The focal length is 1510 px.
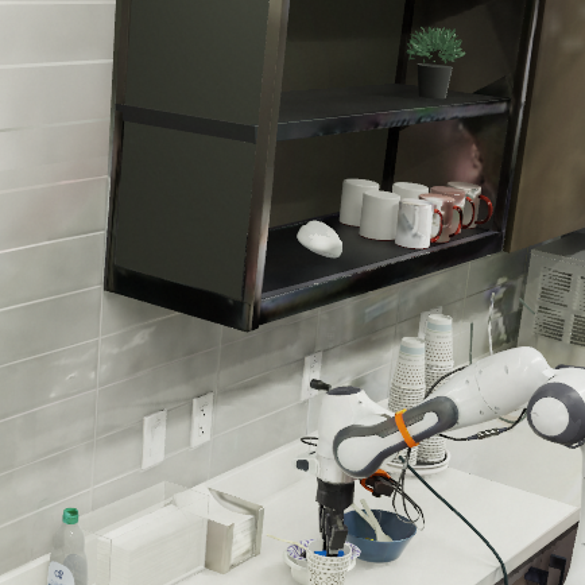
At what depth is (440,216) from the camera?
10.822ft

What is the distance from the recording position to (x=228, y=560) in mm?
3123

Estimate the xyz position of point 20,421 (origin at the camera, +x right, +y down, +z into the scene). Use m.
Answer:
(-0.487, 0.234, 2.764)

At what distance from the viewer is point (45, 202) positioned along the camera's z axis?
2696 millimetres

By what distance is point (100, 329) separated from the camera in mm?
2901

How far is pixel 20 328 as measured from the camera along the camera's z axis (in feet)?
8.895

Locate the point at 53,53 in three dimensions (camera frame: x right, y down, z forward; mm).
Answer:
(-398, -399, 2634)

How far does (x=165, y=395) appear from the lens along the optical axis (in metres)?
3.128

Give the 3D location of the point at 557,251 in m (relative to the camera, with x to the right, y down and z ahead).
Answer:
(0.772, -0.122, 4.379)

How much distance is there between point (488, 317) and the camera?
4452mm

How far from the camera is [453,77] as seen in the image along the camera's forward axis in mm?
3570

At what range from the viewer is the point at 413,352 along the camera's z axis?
3.700 meters
